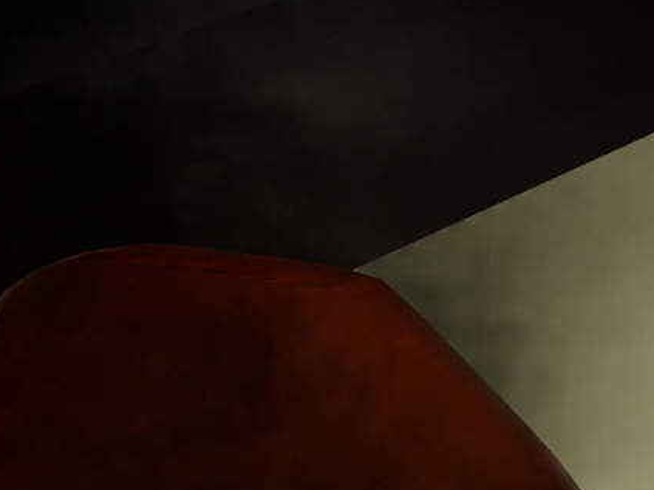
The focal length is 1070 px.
1. please estimate depth for the surface at (538, 220)
a. 325 mm
b. 225 mm
c. 107 mm
d. 155 mm
b.
2. How far is the surface at (415, 87) from me, looking through this camera?
a. 42 mm
b. 84 mm
c. 21 mm
b.
3. What depth would a depth sensor at the camera report for the surface at (449, 283)?
a. 220 mm
b. 316 mm
c. 107 mm
d. 154 mm
a.
